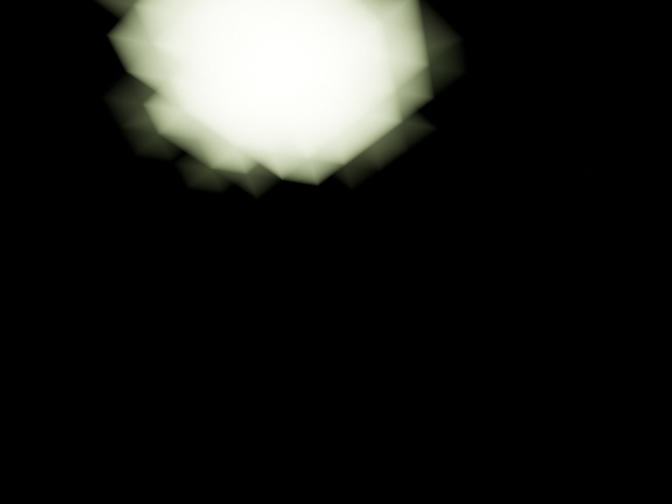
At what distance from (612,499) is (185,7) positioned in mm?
906

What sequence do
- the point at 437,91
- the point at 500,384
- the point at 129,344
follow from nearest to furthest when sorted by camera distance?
1. the point at 437,91
2. the point at 129,344
3. the point at 500,384

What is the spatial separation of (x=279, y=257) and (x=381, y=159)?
135 mm

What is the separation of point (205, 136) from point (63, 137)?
0.106 meters

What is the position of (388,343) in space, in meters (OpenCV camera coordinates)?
(0.055, 0.097, 0.633)

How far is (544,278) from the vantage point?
1.893 feet

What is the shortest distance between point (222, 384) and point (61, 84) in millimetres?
370

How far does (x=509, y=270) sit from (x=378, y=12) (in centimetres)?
28.1

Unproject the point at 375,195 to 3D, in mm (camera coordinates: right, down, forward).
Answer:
(33, -47, 501)

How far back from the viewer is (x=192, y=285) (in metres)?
0.563

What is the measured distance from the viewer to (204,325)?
602 mm

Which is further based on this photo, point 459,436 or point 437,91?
point 459,436

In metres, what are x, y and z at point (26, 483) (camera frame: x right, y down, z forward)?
(-0.414, 0.310, 0.800)

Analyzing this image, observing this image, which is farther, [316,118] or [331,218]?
[331,218]

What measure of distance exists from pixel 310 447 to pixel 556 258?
40.2 centimetres

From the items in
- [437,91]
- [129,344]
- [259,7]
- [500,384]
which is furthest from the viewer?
[500,384]

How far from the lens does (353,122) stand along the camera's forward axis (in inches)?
17.85

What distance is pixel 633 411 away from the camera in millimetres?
743

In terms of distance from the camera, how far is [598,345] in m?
0.650

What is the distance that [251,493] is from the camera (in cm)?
84.7

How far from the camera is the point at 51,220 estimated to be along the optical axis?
0.504 m

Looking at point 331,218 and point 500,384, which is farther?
point 500,384

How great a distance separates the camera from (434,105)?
44.7cm
